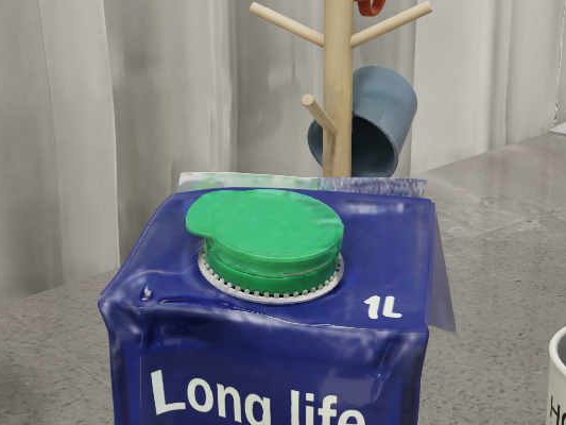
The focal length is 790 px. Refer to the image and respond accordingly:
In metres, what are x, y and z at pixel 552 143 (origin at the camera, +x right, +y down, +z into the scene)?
(0.375, -0.095, 1.102)

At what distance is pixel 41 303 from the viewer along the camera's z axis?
0.64 meters

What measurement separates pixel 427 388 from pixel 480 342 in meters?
0.08

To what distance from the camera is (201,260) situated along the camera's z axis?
7.13 inches

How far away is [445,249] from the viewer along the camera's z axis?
0.73 meters

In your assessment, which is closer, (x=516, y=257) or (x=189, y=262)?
(x=189, y=262)

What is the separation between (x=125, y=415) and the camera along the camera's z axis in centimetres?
17.9

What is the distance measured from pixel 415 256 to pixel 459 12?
910mm

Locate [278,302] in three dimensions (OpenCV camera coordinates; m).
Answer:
(-0.001, 0.019, 0.170)

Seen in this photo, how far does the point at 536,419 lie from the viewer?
1.530 feet

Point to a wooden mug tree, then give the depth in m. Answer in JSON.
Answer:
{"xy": [339, 158], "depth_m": 0.571}

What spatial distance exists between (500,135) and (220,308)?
992 millimetres

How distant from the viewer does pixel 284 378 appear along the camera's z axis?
0.551 ft

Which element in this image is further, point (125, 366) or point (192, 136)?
point (192, 136)

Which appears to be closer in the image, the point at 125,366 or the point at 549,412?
the point at 125,366

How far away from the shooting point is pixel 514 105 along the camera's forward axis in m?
1.14

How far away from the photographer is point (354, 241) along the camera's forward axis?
19.8cm

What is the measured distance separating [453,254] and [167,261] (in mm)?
558
